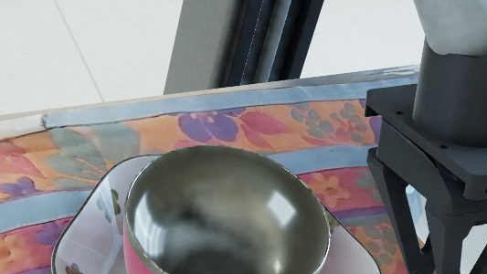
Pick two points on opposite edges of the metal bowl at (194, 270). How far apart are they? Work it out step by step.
True size ≈ 12.4 cm
Opposite edges: (123, 243), (329, 243)
Apparent size = 329 − 123 = 206 px
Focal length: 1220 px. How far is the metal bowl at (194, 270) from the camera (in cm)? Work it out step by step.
Depth = focal length × true size / apparent size = 1220 × 12.4 / 206 = 73.4 cm
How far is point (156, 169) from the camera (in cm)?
73.9
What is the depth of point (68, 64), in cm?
201.8
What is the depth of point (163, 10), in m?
2.175
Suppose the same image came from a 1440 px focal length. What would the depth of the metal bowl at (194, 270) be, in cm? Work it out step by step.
Depth = focal length × true size / apparent size = 1440 × 12.4 / 206 = 86.7 cm
